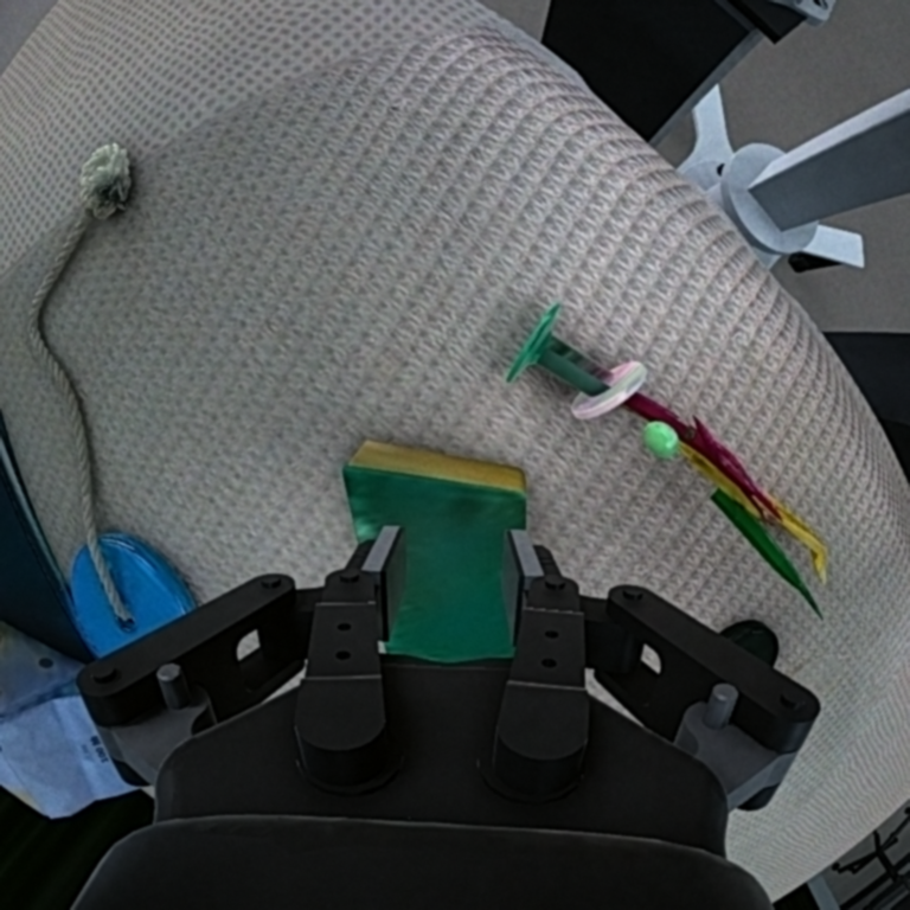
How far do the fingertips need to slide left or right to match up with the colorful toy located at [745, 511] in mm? Right 117mm
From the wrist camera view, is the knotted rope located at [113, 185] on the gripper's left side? Yes
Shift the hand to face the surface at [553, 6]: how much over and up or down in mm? Right 78mm, up 374mm
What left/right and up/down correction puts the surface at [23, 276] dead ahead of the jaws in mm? Left 283mm, up 138mm
